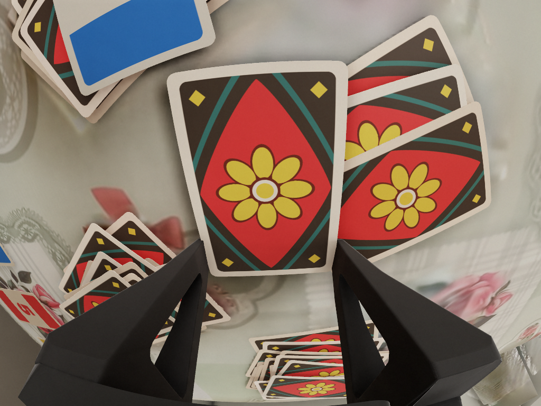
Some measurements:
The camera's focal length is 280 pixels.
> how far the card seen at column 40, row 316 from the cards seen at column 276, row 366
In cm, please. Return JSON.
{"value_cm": 21.4}
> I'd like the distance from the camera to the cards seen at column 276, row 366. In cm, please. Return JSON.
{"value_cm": 18.2}
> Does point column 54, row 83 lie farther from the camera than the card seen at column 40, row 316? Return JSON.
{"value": false}
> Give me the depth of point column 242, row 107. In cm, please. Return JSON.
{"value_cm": 8.0}
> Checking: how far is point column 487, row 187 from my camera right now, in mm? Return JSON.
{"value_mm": 101}
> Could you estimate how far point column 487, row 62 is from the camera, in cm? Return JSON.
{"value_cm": 7.7}
